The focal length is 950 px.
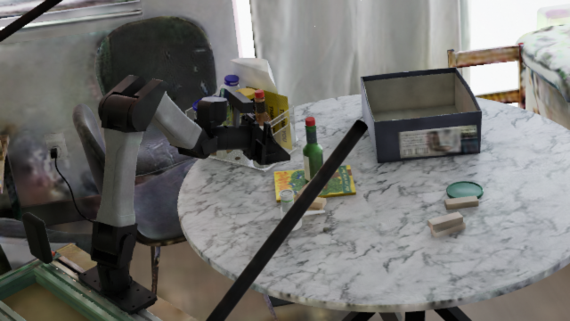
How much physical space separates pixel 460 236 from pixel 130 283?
719mm

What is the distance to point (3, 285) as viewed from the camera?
2.069m

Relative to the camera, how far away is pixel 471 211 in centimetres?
217.4

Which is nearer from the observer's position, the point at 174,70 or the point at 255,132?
the point at 255,132

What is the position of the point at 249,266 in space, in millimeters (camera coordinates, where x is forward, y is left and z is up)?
(1383, 51, -153)

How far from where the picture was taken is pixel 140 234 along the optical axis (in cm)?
270.6

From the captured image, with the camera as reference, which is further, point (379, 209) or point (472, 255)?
point (379, 209)

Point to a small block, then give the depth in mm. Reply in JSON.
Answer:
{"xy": [460, 202], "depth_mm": 2183}

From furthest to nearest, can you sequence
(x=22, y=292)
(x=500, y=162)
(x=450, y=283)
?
1. (x=500, y=162)
2. (x=22, y=292)
3. (x=450, y=283)

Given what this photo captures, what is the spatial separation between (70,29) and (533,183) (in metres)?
1.876

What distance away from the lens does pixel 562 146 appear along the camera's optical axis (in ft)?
7.909

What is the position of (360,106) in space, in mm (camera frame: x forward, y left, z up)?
(2734, -215, 154)

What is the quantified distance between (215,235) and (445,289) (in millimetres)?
554

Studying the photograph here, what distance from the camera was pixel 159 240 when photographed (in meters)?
2.735

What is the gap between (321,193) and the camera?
229.1 cm

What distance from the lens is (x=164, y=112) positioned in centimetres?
199.3

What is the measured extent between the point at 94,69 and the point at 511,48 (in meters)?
1.485

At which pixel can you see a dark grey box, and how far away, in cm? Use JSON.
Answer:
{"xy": [396, 133], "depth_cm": 237.8}

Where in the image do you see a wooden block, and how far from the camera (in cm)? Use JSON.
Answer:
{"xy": [435, 226], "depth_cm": 208.4}

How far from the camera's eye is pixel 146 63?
3457 mm
